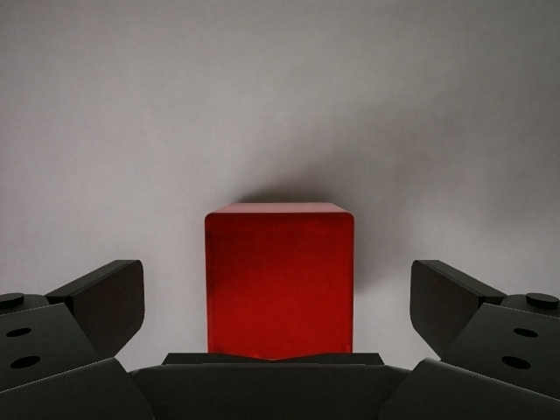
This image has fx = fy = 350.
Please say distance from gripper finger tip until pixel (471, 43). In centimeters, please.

12.9

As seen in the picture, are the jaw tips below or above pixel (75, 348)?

Above.

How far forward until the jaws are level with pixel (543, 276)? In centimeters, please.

3.8

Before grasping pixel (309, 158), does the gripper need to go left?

No.

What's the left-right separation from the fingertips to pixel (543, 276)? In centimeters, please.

right 11.9

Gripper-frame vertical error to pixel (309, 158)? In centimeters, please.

up 4.4

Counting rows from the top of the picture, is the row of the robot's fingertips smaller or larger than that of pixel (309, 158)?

Larger.

